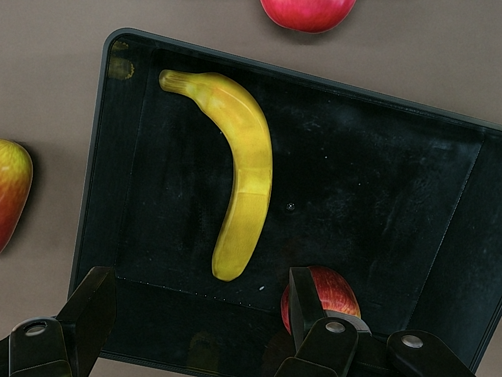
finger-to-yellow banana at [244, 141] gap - 20.1 cm
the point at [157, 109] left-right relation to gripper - Left
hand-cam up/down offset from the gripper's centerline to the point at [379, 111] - 4.1 cm up
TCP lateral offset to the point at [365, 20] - 12.1 cm right
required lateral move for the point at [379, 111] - Right
